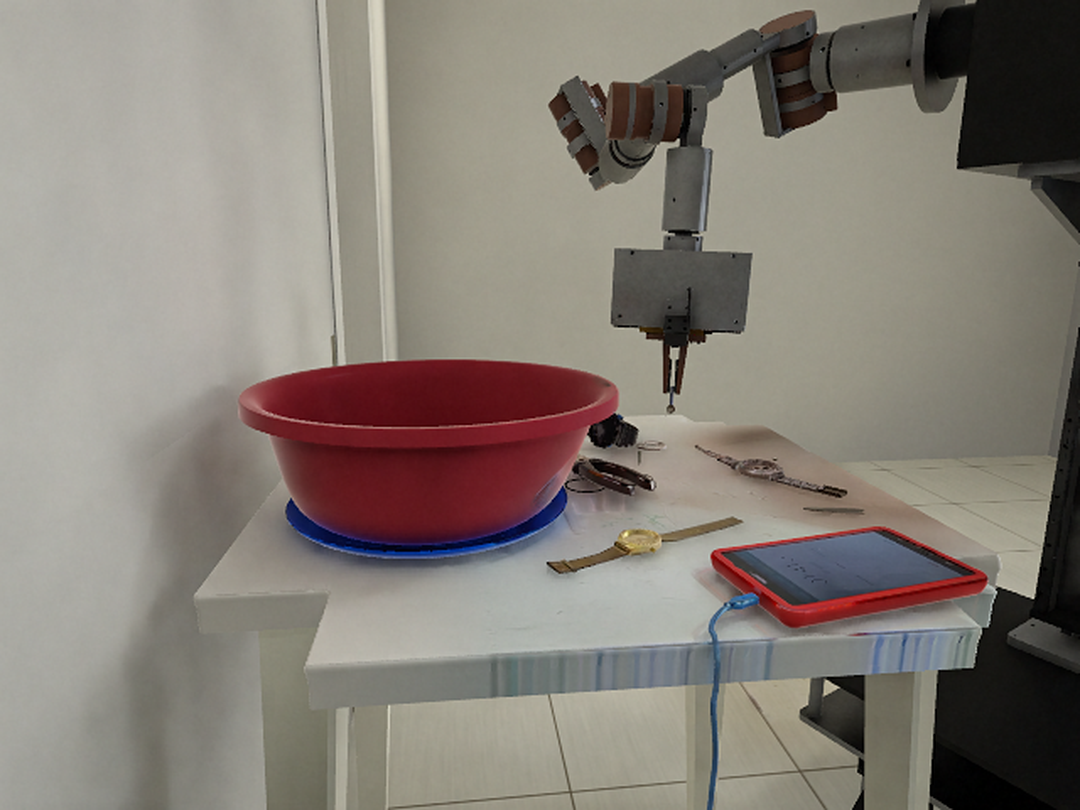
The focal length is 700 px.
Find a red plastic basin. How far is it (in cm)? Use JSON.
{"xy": [395, 475], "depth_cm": 54.5}
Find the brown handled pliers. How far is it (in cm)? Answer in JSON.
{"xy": [593, 473], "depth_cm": 77.6}
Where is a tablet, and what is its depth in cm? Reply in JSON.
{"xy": [851, 557], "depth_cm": 56.6}
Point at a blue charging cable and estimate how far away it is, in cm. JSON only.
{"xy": [748, 601], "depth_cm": 49.8}
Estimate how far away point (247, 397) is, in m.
0.621
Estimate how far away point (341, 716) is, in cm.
53.2
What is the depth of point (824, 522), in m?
0.684
